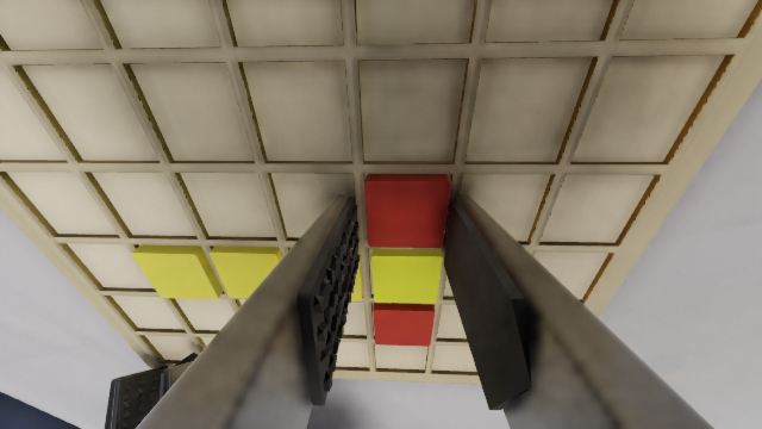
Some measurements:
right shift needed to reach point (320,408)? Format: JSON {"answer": false}
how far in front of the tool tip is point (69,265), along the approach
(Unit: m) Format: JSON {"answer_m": 0.007}
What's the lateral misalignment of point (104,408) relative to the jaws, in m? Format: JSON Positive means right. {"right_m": -0.223}
